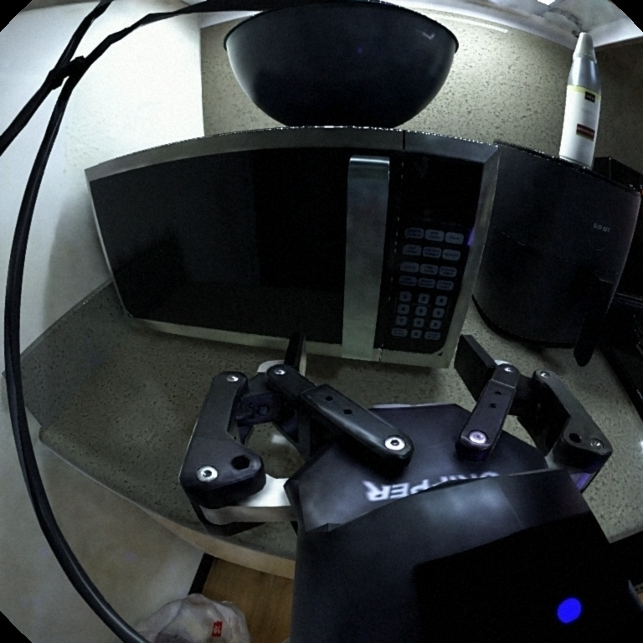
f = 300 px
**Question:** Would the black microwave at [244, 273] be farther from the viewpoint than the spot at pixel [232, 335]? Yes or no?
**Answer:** No

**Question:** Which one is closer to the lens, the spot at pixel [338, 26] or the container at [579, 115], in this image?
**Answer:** The spot at pixel [338, 26]

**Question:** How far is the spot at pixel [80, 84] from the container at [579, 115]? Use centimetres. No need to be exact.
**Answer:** About 69 centimeters

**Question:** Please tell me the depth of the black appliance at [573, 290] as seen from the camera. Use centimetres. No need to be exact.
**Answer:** About 33 centimeters

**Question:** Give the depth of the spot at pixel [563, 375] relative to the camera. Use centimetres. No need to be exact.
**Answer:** About 35 centimeters

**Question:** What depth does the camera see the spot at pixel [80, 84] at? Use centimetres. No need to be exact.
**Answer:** About 22 centimeters

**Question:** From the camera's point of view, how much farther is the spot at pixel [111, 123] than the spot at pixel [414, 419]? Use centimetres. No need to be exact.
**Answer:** About 22 centimeters

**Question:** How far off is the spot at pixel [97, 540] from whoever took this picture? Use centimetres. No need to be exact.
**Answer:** About 32 centimeters

